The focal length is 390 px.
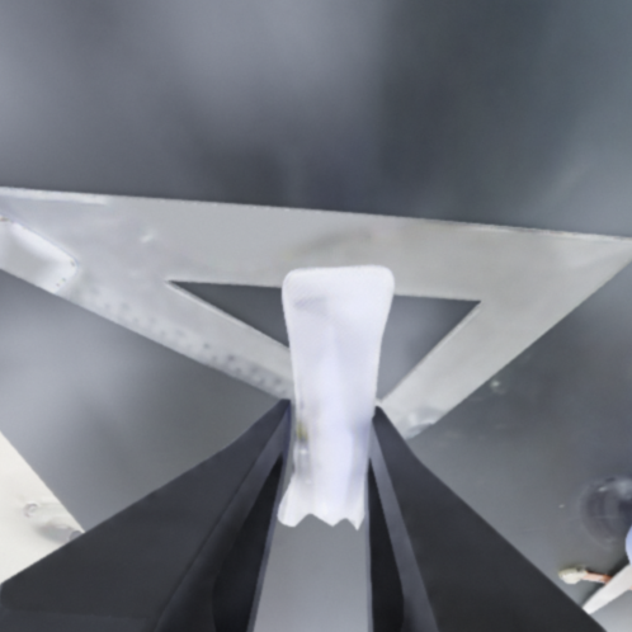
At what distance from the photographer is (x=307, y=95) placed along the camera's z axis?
0.10 metres

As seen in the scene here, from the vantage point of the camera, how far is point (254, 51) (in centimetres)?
10.1

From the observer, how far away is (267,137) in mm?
110

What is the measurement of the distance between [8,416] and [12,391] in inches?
0.74

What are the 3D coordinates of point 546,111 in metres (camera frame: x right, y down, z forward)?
(0.059, -0.052, 0.099)

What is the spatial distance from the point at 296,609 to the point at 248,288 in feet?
0.89

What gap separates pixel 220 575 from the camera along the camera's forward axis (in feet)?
0.28

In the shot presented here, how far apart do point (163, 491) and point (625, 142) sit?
13.4 centimetres

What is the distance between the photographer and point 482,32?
93mm

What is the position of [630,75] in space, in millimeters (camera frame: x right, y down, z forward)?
(76, -58, 93)

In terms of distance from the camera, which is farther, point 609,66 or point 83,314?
point 83,314

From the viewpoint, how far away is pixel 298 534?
221 millimetres

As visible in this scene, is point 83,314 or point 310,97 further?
point 83,314

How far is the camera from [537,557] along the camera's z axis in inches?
8.42

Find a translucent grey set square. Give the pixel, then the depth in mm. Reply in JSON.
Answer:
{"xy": [113, 236], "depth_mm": 128}

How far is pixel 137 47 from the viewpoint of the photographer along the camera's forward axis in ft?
0.34

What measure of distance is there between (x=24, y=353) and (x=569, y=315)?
205 millimetres

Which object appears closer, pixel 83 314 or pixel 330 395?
pixel 330 395
